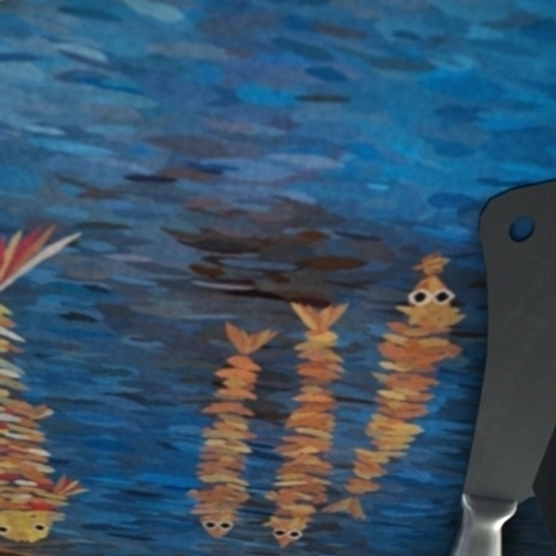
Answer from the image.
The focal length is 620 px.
For pixel x=449, y=302 versus pixel x=289, y=135, closer to the camera is pixel x=289, y=135.
Seen from the camera, pixel x=324, y=338 lies at a depth of 25.1 cm.
The image puts pixel x=528, y=391 at a depth of 26.0 cm.
The offset in depth of pixel x=98, y=515 relative to pixel x=411, y=313 is 7.6 cm.
